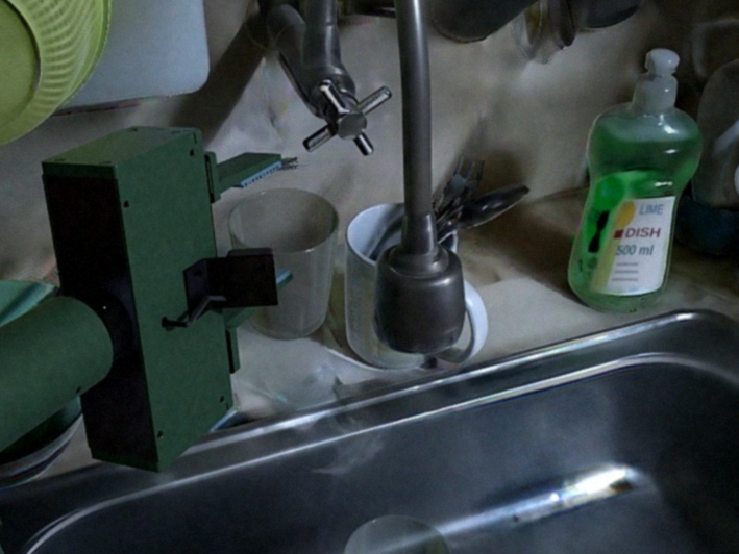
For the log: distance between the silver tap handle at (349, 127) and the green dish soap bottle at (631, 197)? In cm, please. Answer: approximately 25.2 cm
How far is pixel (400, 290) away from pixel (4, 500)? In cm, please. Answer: approximately 32.2 cm
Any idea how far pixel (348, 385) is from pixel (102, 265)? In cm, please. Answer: approximately 34.3 cm
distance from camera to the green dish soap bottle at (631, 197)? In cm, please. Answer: approximately 79.5 cm
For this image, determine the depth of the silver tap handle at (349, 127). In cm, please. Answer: approximately 65.2 cm
